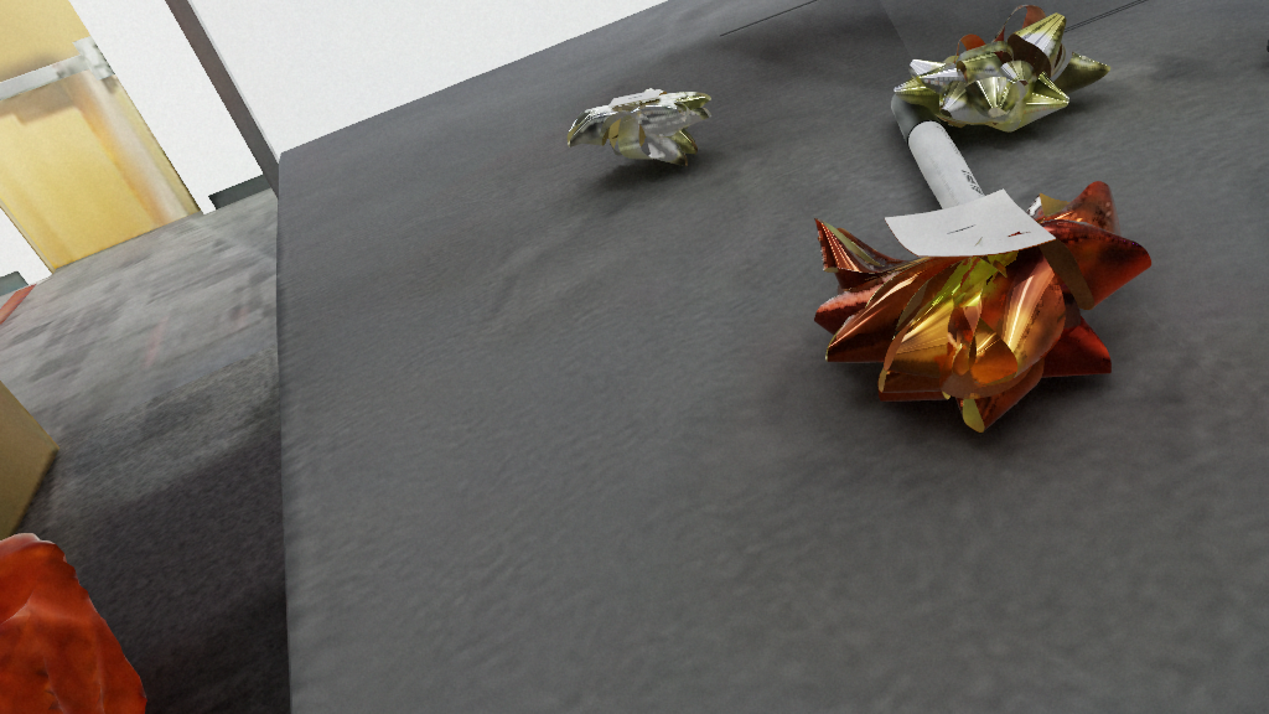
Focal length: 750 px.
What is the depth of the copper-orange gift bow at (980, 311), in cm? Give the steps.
Real span: about 5.3 cm
Opposite edges: (833, 335), (1116, 290)
Span in pixels = sqrt((1116 - 833)^2 + (335 - 290)^2) = 287 px
Depth = focal length * real span / span in pixels = 750 * 5.3 / 287 = 13.9 cm
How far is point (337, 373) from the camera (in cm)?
25.3
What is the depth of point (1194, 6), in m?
0.305
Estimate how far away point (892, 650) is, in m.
0.113
